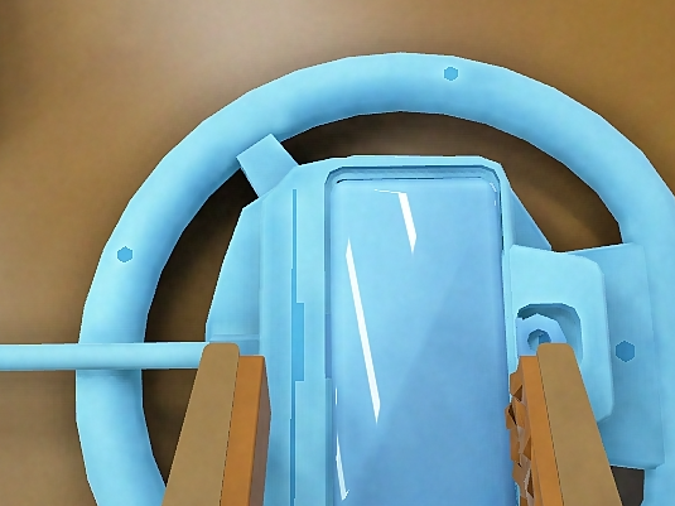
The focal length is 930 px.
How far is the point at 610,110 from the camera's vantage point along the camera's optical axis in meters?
0.17

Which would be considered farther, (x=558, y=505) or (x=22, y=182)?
(x=22, y=182)

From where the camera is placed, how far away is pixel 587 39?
173 millimetres

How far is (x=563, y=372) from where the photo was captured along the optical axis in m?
0.11

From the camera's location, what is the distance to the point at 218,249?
16.5 centimetres

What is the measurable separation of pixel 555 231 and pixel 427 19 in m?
0.05

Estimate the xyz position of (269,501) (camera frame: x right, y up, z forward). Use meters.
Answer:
(-0.009, -0.033, 0.127)

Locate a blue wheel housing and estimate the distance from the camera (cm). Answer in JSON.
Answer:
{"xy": [628, 361], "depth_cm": 14.5}

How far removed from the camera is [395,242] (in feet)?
0.44

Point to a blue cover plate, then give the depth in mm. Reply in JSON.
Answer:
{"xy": [422, 438], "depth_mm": 128}

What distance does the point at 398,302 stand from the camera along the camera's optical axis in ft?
0.44

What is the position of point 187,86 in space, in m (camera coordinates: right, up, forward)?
(-0.028, 0.031, 0.173)

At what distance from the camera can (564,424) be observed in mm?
104

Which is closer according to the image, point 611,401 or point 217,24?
point 611,401

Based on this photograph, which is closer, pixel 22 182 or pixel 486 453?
pixel 486 453

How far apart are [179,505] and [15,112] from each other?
10.0 cm

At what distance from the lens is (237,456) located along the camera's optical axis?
0.337 feet

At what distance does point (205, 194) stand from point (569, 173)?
6.5 centimetres
